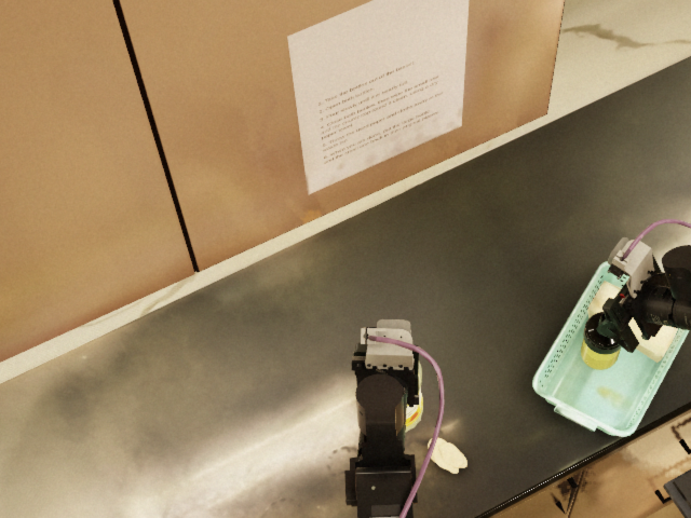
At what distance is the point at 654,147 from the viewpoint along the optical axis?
232.4cm

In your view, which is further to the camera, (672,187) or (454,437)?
(672,187)

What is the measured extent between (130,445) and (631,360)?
82.8cm

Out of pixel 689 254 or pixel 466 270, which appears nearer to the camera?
pixel 689 254

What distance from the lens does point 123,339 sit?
85.95 inches

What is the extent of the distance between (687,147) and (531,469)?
68.4 cm

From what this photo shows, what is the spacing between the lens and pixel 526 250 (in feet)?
7.32

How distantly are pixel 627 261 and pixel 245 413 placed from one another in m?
0.67

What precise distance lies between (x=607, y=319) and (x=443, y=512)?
0.40 meters

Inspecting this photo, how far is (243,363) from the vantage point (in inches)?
84.68

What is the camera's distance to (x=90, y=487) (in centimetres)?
205.6

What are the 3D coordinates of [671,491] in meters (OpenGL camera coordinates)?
(0.505, -0.361, -2.002)

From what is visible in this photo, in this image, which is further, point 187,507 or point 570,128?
point 570,128

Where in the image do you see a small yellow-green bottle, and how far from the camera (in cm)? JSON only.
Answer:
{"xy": [588, 355], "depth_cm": 207.9}

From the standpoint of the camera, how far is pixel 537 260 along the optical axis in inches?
87.42

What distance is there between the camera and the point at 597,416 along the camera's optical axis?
2.07m

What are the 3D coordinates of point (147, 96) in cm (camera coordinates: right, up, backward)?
(-19.5, 16.0, -127.1)

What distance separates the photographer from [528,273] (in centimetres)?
220.9
